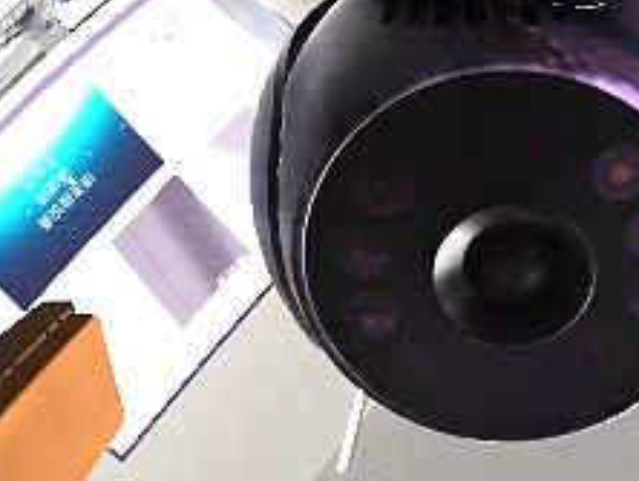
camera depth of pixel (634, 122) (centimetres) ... 10
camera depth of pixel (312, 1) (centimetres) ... 22
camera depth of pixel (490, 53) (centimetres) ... 10
